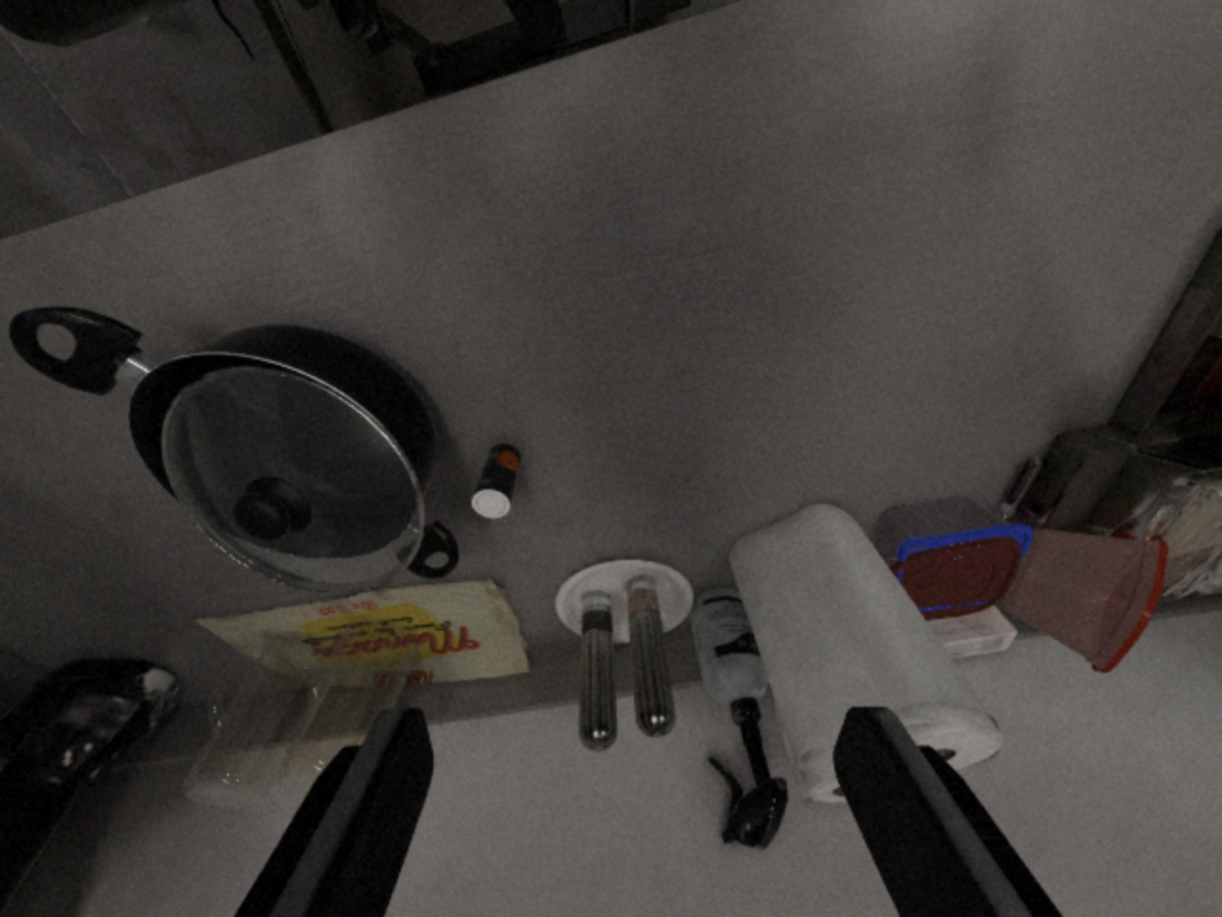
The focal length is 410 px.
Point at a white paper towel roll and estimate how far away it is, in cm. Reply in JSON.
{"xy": [812, 572], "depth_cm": 52.5}
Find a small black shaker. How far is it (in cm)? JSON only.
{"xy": [505, 463], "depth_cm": 47.3}
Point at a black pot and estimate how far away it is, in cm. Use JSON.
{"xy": [310, 348], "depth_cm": 35.9}
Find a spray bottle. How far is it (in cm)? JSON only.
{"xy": [764, 812], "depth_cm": 48.3}
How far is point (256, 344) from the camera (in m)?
0.339
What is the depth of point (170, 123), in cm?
60.3
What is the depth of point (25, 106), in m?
0.451
